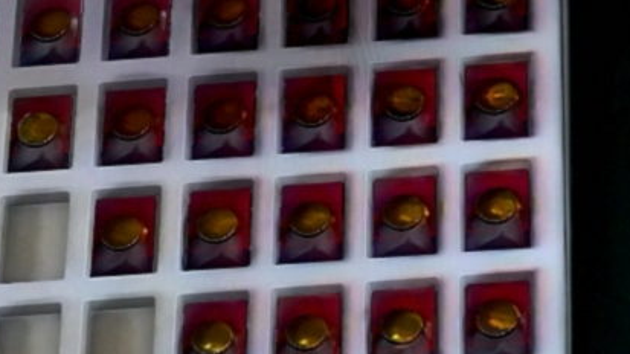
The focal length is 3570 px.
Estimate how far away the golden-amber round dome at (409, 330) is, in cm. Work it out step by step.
Real size ≈ 3.2 cm
Edge pixels: (372, 330), (434, 330)
Size in the image = 434 - 372 = 62 px
Distance = focal length × real size / size in the image = 3570 × 3.2 / 62 = 184.3 cm
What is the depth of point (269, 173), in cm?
189.9
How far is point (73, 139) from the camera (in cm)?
192.4
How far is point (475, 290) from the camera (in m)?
1.852
